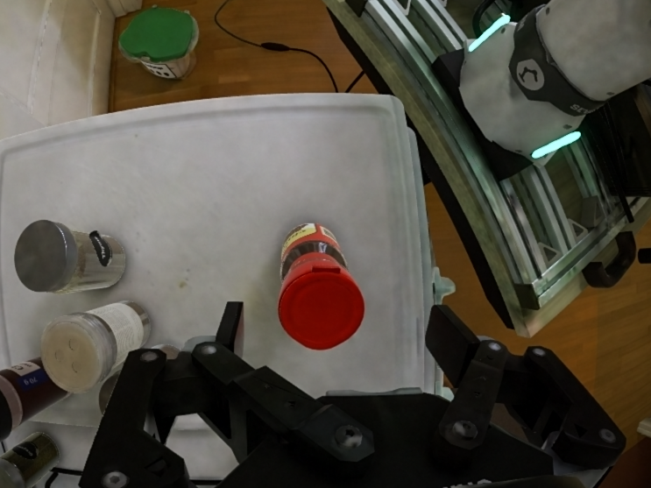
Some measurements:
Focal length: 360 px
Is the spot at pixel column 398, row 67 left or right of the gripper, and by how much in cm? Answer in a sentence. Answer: My estimate is 13.5 cm right.
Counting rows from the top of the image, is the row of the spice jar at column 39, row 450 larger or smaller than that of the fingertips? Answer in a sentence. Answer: The row number is larger for the spice jar at column 39, row 450.
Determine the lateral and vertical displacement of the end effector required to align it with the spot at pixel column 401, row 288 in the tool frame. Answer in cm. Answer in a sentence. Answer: To line the gripper up with the spot at pixel column 401, row 288 in its own frame, it should move 7.9 cm right and 4.0 cm down.
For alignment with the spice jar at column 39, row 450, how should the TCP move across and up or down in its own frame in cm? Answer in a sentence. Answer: Correction is 28.1 cm left and 19.8 cm down.
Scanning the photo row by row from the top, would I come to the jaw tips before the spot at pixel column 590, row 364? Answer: Yes.
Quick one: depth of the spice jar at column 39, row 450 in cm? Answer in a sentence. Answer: I'd estimate 28.7 cm.
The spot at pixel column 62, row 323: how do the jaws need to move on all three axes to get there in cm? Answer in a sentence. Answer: I'd say 15.0 cm left, 1.2 cm down and 0.6 cm forward.
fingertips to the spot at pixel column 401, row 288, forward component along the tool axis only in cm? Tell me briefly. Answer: Something like 12.0 cm.
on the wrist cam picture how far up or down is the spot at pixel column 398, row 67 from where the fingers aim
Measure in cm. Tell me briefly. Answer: Target offset 19.2 cm up.
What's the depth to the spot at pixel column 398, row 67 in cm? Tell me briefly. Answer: About 41.1 cm.
